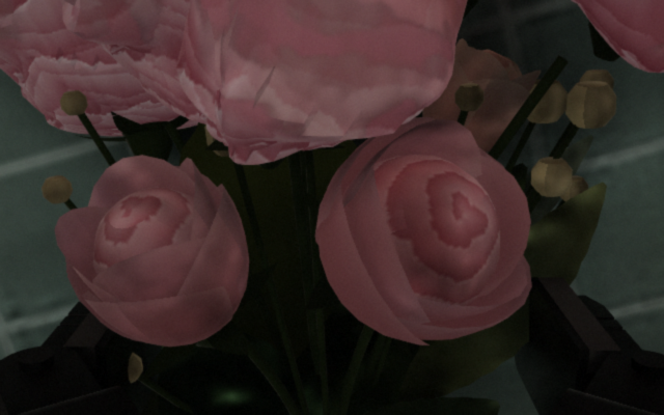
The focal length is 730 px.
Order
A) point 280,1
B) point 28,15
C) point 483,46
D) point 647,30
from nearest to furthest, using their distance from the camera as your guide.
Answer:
point 280,1 → point 647,30 → point 28,15 → point 483,46

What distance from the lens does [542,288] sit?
13.8cm

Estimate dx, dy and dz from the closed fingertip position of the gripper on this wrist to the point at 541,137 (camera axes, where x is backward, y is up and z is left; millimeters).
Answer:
(-26, 39, -50)

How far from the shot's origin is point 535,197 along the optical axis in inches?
5.92

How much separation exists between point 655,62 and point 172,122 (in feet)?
0.300

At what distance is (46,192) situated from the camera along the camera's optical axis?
138mm

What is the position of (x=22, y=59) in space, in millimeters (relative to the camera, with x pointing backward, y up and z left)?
(-134, 27, 57)

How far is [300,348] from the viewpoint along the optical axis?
165mm

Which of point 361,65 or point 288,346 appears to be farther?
point 288,346

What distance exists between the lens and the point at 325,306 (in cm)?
10.4

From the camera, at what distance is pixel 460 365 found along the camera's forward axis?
145 mm

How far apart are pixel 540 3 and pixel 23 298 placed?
150mm

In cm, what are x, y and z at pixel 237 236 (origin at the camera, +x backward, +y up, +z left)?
(-10.6, -0.4, 1.4)

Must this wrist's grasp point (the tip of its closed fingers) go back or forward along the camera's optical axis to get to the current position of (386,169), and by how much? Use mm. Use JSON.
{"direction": "back", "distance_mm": 60}

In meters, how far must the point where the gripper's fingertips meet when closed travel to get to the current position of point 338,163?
0.031

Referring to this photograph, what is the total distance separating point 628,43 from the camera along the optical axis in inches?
3.54

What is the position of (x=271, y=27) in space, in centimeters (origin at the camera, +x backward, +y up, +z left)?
(-6.6, 1.6, 0.6)

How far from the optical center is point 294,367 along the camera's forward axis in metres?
0.142

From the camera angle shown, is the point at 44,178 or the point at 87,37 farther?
the point at 44,178

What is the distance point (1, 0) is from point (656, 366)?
0.403 ft

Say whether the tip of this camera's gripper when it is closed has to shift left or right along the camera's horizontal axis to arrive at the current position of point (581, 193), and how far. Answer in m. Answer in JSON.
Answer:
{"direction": "right", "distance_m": 0.048}

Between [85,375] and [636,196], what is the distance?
139 mm

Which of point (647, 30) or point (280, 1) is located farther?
point (647, 30)

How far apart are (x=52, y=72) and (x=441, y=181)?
0.256 ft

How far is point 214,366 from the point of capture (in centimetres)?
14.2

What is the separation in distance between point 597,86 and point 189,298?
0.091m

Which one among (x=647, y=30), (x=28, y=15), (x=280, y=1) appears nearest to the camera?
(x=280, y=1)
